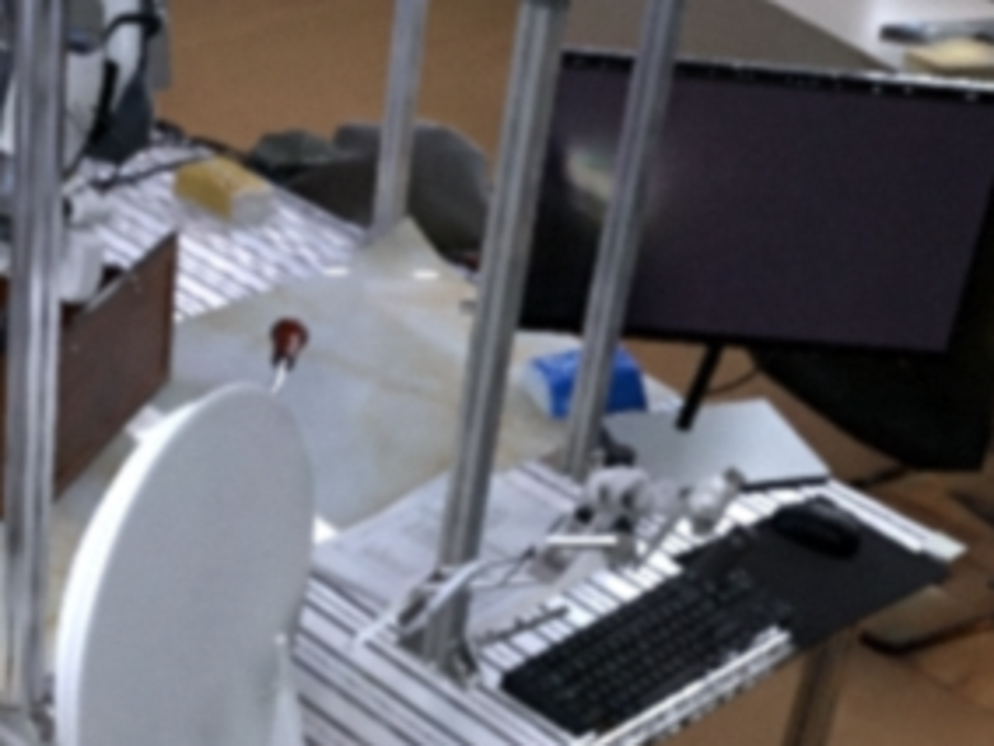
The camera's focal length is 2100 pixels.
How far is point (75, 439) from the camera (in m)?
2.315
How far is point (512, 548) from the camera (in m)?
2.310
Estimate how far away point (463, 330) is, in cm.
274.6
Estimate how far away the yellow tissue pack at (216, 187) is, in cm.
294.0
